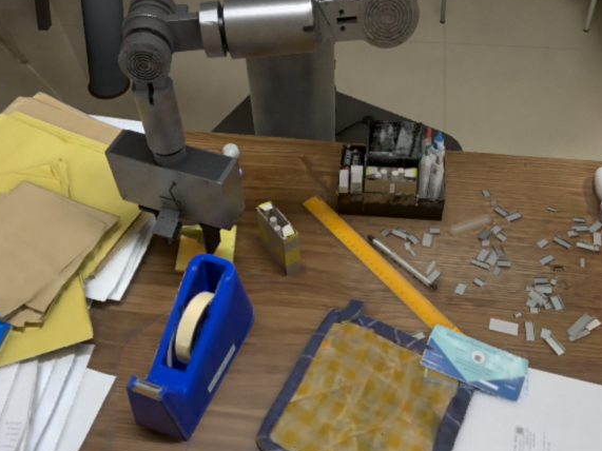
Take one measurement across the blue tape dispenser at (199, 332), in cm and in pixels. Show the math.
Real span ≈ 20.7 cm
Endpoints: (150, 428), (234, 266)
Span in the image = √((234 - 150)² + (428 - 266)²) = 182 px
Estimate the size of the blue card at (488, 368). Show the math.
Real span ≈ 12.2 cm
Endpoints: (427, 344), (523, 382)
Span in the image = √((523 - 427)² + (382 - 344)²) = 103 px
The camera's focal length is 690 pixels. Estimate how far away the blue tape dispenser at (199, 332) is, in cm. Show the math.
Depth = focal length · real span / span in the image = 690 · 20.7 / 182 = 78.5 cm
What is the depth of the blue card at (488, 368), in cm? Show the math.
Depth = focal length · real span / span in the image = 690 · 12.2 / 103 = 81.7 cm
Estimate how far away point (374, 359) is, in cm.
83.3
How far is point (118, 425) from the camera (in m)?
0.803
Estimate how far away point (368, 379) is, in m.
0.818
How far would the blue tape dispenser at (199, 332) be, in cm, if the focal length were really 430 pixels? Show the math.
Depth = focal length · real span / span in the image = 430 · 20.7 / 182 = 48.9 cm
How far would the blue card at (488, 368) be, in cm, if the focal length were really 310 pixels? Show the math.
Depth = focal length · real span / span in the image = 310 · 12.2 / 103 = 36.7 cm
